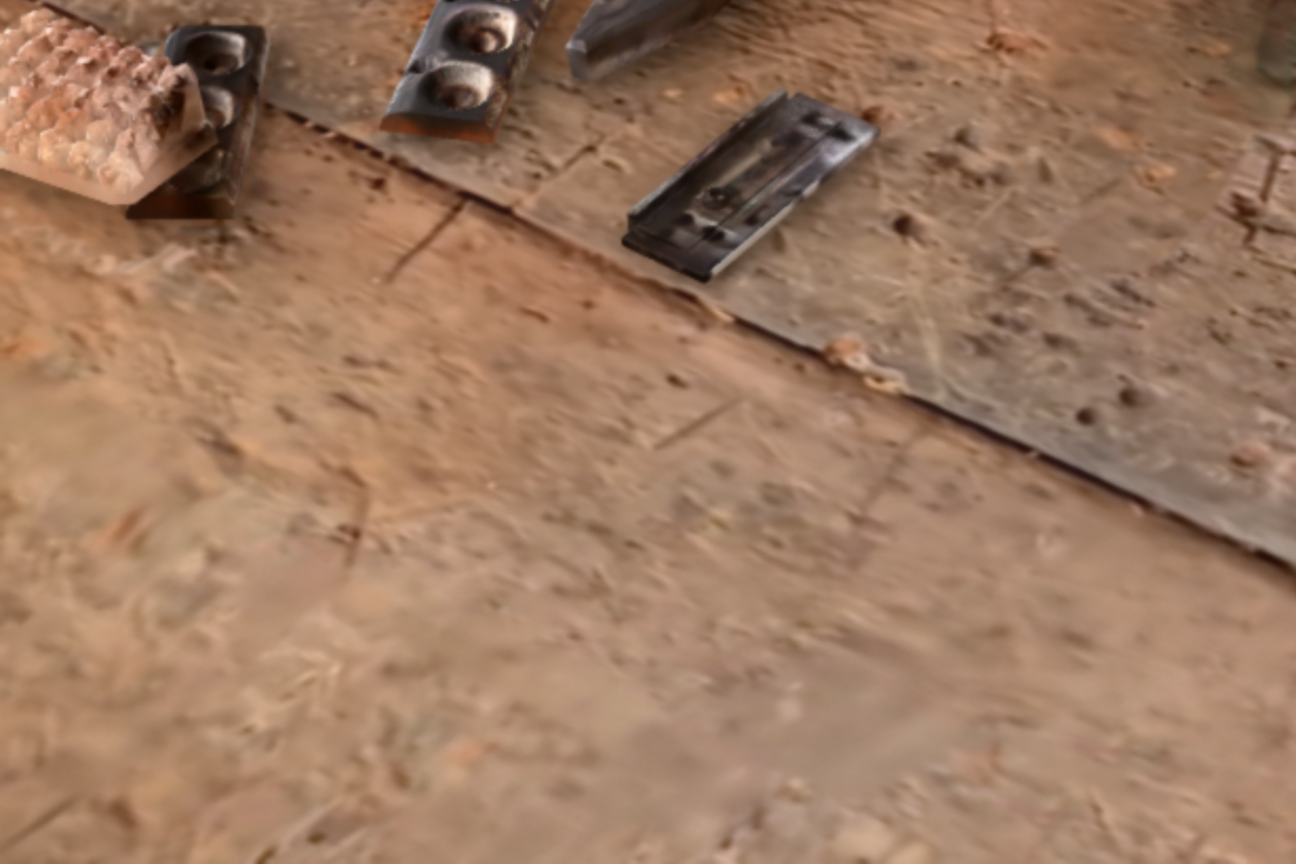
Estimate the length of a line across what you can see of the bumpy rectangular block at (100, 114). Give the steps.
Actual span ≈ 4.7 cm
Endpoints: (75, 191), (124, 44)
Apparent span = √((124 - 75)² + (191 - 44)²) = 155 px
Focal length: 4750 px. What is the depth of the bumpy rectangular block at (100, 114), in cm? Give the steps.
Depth = focal length × actual span / apparent span = 4750 × 4.7 / 155 = 144.0 cm
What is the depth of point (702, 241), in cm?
136.4
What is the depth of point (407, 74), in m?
1.421
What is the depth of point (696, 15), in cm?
143.6
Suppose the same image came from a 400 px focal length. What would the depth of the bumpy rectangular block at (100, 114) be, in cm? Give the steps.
Depth = focal length × actual span / apparent span = 400 × 4.7 / 155 = 12.1 cm
